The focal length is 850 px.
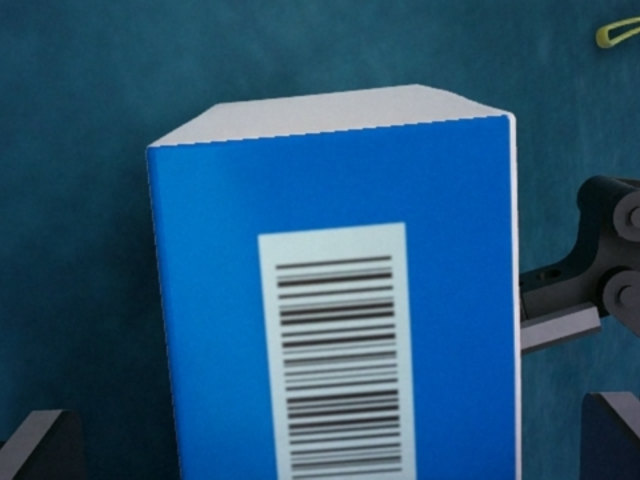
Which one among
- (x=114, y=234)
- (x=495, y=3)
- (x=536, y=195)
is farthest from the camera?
(x=536, y=195)

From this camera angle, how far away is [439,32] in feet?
0.93

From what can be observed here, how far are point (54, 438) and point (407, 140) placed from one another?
0.07 metres

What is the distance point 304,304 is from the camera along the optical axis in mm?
125

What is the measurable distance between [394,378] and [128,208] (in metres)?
0.09

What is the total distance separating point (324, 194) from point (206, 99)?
99mm

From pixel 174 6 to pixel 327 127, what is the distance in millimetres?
94

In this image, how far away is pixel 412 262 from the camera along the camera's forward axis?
12.4 centimetres

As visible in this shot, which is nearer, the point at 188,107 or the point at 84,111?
the point at 84,111

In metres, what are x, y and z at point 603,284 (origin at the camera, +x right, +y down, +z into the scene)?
(0.067, 0.011, 0.203)

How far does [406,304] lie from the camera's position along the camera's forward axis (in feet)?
0.41

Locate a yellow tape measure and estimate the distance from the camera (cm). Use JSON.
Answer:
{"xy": [603, 34], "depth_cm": 36.8}

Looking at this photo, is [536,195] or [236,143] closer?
[236,143]

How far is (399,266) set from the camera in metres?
0.12

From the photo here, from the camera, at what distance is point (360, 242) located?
12.3 cm

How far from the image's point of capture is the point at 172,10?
7.91 inches

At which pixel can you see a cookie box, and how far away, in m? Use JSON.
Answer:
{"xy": [328, 296], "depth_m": 0.124}

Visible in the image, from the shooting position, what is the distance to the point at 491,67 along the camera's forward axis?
1.018 feet

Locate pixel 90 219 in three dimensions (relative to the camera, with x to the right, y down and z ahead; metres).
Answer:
(-0.051, -0.005, 0.190)
